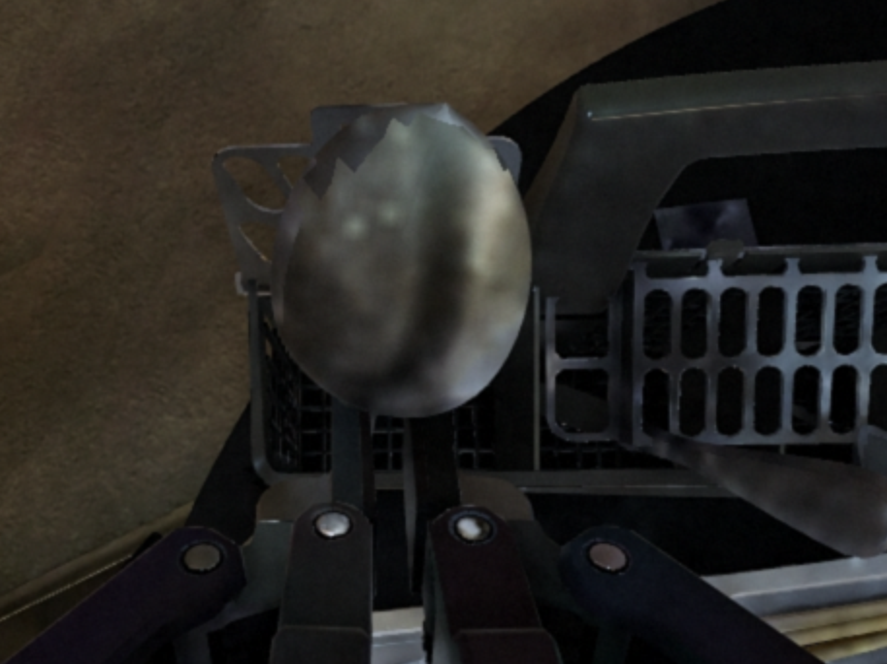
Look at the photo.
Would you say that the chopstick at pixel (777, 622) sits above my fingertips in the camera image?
no

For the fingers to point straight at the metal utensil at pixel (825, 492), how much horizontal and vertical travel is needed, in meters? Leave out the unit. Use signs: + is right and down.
[0.110, 0.037]

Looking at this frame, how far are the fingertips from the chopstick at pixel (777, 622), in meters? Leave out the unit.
0.304

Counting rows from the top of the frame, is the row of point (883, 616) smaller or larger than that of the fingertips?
larger

